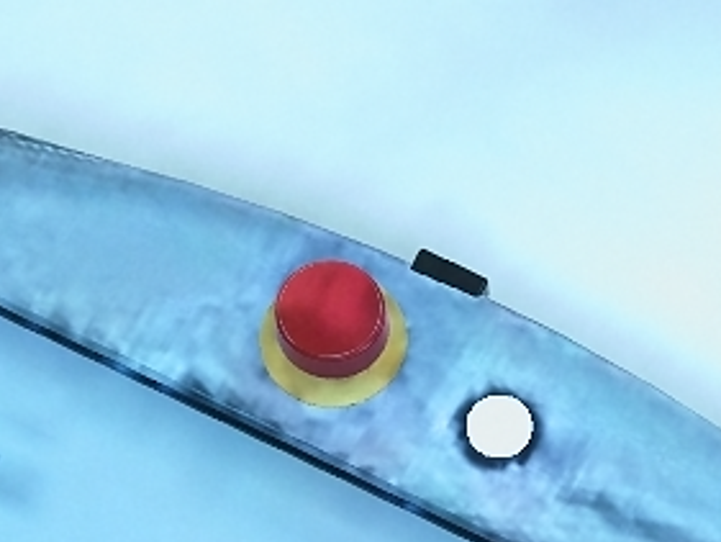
Q: What's the camera's distance to the spot at (599, 363)? (Unit: meters) Answer in JSON.
A: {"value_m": 1.69}
Q: What's the z-distance of the spot at (388, 196) from the camera? (Unit: meters) Answer in JSON.
A: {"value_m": 1.76}
Q: Find the depth of the spot at (593, 142). (Unit: meters) Answer in JSON.
A: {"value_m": 1.77}
Q: distance from camera to the spot at (583, 242)? (Unit: meters) Answer in JSON.
A: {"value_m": 1.75}
Q: How far away does the spot at (511, 378) sit from the point where this was shot? (Unit: meters) Answer in JSON.
A: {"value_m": 1.69}
Q: Find the depth of the spot at (360, 34). (Unit: meters) Answer in JSON.
A: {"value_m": 1.79}
